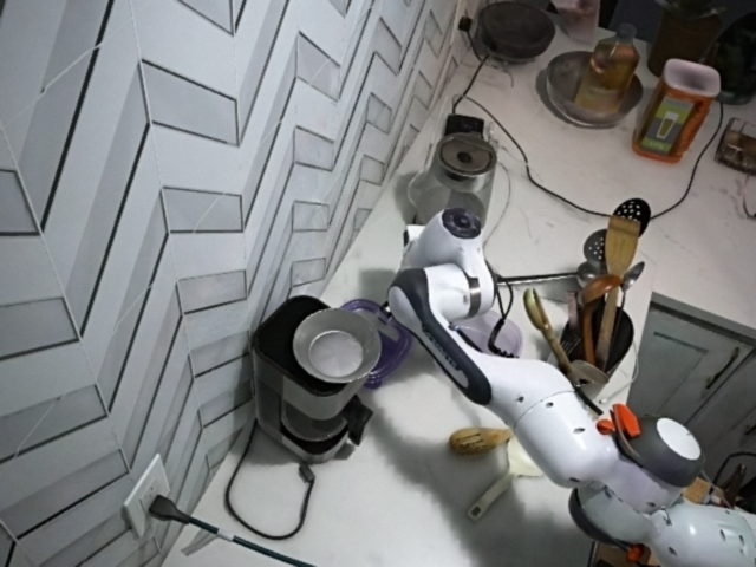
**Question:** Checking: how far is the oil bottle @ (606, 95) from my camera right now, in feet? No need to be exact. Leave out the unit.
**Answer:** 6

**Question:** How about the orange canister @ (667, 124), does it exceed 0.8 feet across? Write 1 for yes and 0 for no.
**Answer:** 0

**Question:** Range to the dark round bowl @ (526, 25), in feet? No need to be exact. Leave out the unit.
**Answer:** 7

